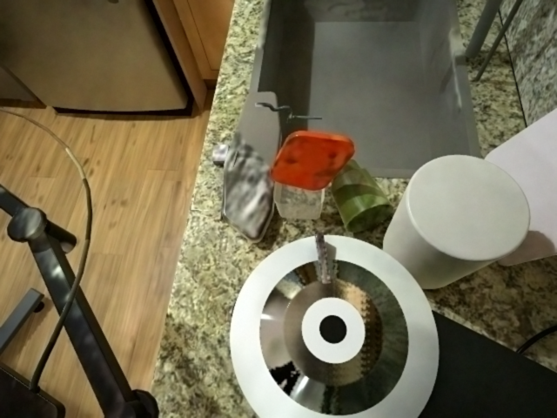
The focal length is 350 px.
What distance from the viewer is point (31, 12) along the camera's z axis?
4.134 ft

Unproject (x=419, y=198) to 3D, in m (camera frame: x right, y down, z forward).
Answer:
(0.162, -0.012, 0.398)

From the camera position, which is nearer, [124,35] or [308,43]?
[308,43]

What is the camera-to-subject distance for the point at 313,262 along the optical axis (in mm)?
247

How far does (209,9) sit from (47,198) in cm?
115.0

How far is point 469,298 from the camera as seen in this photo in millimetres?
518

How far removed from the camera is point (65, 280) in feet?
1.218

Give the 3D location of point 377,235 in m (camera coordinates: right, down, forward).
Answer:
(0.162, 0.043, 0.570)

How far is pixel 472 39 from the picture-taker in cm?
67.9

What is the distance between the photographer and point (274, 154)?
2.013 feet

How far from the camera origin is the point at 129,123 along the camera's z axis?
181.5cm

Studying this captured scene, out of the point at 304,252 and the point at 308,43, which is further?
the point at 308,43

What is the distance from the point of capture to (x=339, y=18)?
1012 millimetres

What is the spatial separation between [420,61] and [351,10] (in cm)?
24.8

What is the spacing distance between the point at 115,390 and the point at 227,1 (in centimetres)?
142.1

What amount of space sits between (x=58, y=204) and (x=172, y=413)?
4.901 feet
